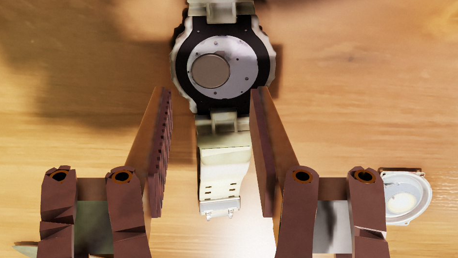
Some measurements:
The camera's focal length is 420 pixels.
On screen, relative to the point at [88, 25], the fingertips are lower.
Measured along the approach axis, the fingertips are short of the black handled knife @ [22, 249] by 4.0 cm.
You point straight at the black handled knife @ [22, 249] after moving 12.8 cm to the left and 13.8 cm down.
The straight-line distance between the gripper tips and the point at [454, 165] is 16.8 cm.
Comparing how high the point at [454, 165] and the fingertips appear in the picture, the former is lower.
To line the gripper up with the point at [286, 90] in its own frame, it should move 4.2 cm to the right and 1.6 cm down.
